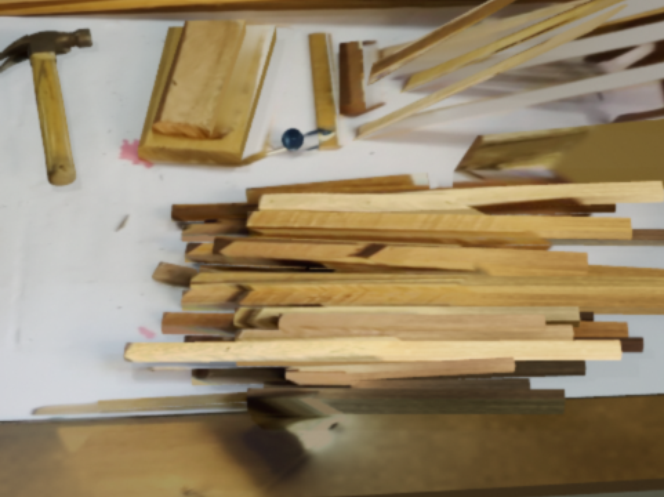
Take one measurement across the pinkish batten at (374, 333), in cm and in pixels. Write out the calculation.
Real size: about 32.9 cm
Opposite edges: (234, 334), (572, 332)
Apparent size = sqrt((572 - 234)^2 + (334 - 332)^2) = 338 px
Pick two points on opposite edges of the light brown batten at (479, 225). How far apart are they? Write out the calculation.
Real size: about 39.9 cm
Opposite edges: (247, 222), (632, 228)
Apparent size = sqrt((632 - 247)^2 + (228 - 222)^2) = 385 px
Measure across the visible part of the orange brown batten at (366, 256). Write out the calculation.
Real size: about 37.9 cm
Opposite edges: (212, 249), (587, 266)
Apparent size = sqrt((587 - 212)^2 + (266 - 249)^2) = 375 px
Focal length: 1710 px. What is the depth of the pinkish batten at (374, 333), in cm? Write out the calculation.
Distance = focal length * real size / apparent size = 1710 * 32.9 / 338 = 166.4 cm
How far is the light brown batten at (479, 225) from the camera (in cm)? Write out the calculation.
Distance = focal length * real size / apparent size = 1710 * 39.9 / 385 = 177.2 cm
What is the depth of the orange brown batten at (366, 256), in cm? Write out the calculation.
Distance = focal length * real size / apparent size = 1710 * 37.9 / 375 = 172.8 cm
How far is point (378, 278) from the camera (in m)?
1.73
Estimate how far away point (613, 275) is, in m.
1.75
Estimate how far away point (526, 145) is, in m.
1.85
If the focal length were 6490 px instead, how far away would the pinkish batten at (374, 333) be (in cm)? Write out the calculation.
Distance = focal length * real size / apparent size = 6490 * 32.9 / 338 = 631.7 cm
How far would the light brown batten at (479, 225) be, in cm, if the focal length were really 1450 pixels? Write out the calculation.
Distance = focal length * real size / apparent size = 1450 * 39.9 / 385 = 150.3 cm
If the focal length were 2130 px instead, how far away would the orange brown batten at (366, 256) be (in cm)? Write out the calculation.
Distance = focal length * real size / apparent size = 2130 * 37.9 / 375 = 215.3 cm
